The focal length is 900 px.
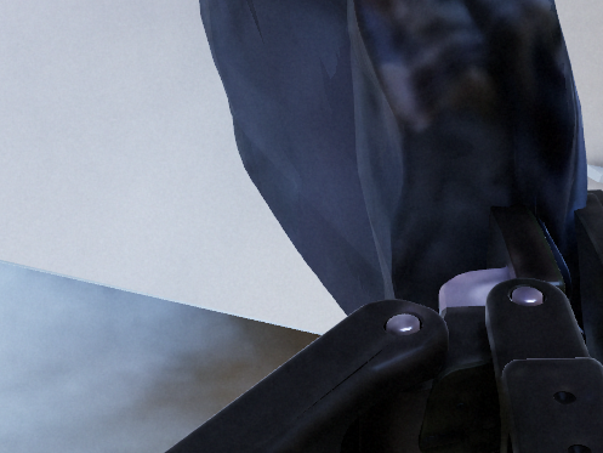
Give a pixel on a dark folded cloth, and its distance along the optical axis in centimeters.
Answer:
(369, 54), 17.0 centimeters

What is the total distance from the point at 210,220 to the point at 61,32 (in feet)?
0.432

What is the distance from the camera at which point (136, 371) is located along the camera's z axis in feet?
2.847

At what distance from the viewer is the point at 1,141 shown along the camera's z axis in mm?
467

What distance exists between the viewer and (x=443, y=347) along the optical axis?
0.400 feet

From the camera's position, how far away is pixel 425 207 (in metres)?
0.169

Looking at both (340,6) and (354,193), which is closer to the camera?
(340,6)

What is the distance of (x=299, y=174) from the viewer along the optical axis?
0.284m

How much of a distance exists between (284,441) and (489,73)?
3.10 inches

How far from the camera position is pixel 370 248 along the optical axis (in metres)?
0.242

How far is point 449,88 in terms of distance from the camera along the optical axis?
0.157m

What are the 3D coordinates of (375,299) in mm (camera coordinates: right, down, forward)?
(21, 20, 251)

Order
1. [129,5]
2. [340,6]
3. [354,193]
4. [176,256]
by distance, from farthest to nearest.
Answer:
[176,256]
[129,5]
[354,193]
[340,6]

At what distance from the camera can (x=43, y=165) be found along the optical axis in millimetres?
478

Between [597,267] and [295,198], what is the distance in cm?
16.4

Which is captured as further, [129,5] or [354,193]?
[129,5]

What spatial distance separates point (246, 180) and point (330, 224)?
24.9 centimetres

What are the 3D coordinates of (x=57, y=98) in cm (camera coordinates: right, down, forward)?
(-12.2, -6.5, 46.6)
